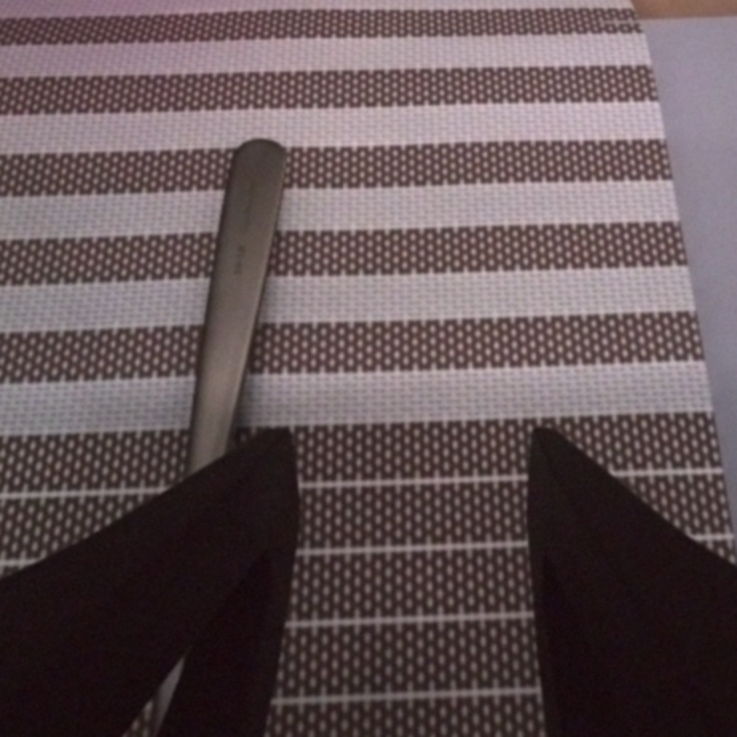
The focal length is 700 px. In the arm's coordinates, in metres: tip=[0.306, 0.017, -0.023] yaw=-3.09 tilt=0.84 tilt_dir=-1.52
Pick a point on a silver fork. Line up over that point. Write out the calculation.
Silver fork: at (225, 327)
Spot straight below the gripper: (425, 513)
Gap right in the picture ≈ -0.043 m
Gap up in the picture ≈ 0.038 m
Picture right, in the arm's axes = (cos(yaw), sin(yaw)) = (cos(-3.09), sin(-3.09)) = (-0.999, -0.052)
Picture up, in the arm's axes = (-sin(yaw), cos(yaw)) = (0.052, -0.999)
Move = gap right × picture right + gap up × picture up = -0.043 × (-0.999, -0.052) + 0.038 × (0.052, -0.999) = (0.045, -0.036) m
Goal = tip + move = (0.306, 0.017) + (0.045, -0.036) = (0.351, -0.019) m
Distance to move = √(0.045² + (-0.036)²) = 0.058 m
Lined up before the move (within 0.02 m)? 0.058 ≥ 0.02, so no
